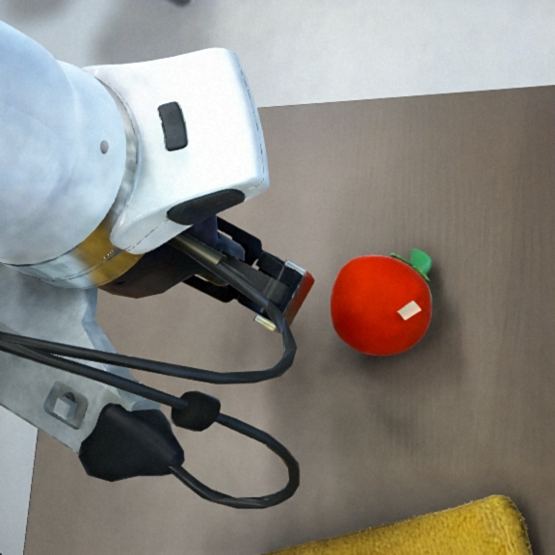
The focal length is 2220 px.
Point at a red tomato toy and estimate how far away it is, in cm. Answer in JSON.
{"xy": [365, 293], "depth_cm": 109.9}
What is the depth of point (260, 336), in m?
1.16
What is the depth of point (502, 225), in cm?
115.3
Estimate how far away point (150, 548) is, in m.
1.13
